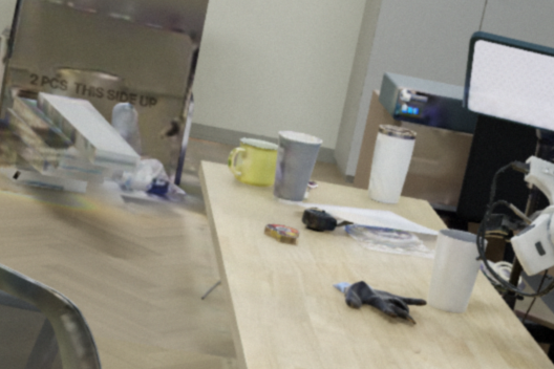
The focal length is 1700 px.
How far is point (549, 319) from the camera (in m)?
3.871
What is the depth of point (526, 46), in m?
3.016
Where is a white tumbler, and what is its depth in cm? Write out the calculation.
Location: (389, 181)
Edge pixels: (381, 202), (397, 134)
Size in the image = √((397 - 381)² + (202 - 134)²) = 70 px
Real size ≈ 15.2 cm
Distance from the camera = focal length × real size / size in the image = 1700 × 15.2 / 70 = 369.1 cm
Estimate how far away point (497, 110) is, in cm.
317.5
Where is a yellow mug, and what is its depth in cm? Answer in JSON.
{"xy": [256, 156], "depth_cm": 353.1}
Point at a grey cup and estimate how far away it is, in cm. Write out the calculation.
Location: (299, 153)
Edge pixels: (286, 204), (300, 133)
Size in the image = √((300 - 286)² + (204 - 133)²) = 72 px
Real size ≈ 15.5 cm
Distance from the camera = focal length × real size / size in the image = 1700 × 15.5 / 72 = 366.0 cm
